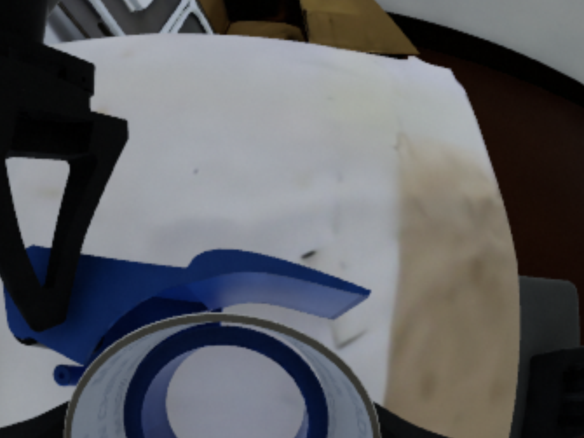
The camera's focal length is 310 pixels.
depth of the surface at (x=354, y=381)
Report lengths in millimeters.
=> around 70mm
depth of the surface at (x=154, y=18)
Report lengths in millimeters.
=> around 537mm
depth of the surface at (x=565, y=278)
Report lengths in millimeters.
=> around 704mm
